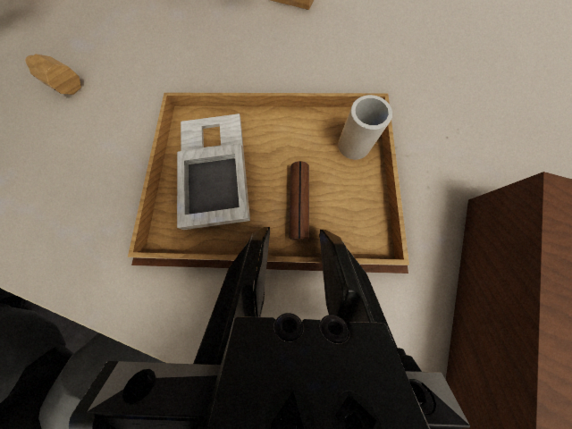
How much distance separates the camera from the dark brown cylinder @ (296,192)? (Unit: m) 0.128
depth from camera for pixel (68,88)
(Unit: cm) 16.8
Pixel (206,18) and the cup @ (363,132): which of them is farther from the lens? pixel (206,18)
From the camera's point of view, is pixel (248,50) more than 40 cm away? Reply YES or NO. NO.
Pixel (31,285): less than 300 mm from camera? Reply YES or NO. YES.
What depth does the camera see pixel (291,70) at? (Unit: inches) 6.9
